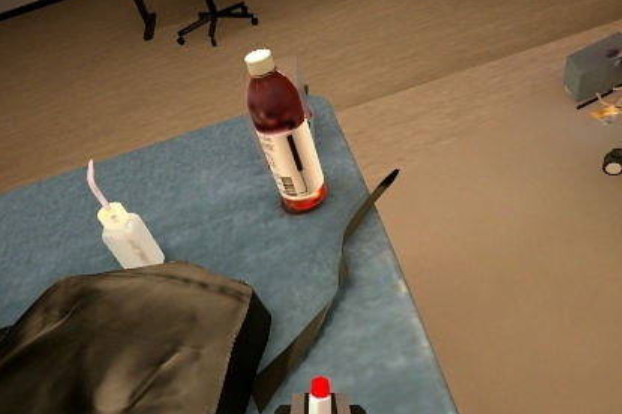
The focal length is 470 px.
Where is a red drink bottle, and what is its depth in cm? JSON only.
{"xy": [279, 144], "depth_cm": 56.8}
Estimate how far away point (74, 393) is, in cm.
42.6
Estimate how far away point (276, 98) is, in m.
0.532
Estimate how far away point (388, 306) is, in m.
0.497
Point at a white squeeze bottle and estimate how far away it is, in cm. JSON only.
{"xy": [125, 248], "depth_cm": 57.8}
